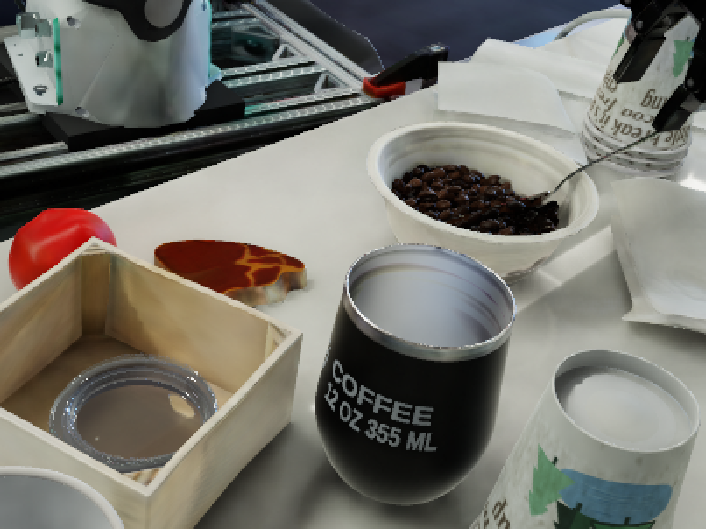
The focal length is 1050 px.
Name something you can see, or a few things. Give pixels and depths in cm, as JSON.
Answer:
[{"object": "white bowl", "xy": [465, 142], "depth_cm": 75.8}, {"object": "black tumbler", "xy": [426, 300], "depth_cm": 53.3}]

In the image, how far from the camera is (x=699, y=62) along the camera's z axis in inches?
24.91

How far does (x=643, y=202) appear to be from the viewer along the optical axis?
2.491 feet

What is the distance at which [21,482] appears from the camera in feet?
1.20

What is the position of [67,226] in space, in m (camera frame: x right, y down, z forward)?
(-0.163, -0.022, 0.597)

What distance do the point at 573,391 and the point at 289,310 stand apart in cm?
24.3

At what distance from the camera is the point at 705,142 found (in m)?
0.92

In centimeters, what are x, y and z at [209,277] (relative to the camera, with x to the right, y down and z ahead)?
(-8.8, 0.8, 64.1)

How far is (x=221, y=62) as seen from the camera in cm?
113.9

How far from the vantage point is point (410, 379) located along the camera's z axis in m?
0.46

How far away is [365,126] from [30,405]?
1.327 feet

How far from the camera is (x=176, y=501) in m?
0.46

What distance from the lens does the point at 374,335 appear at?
459 mm
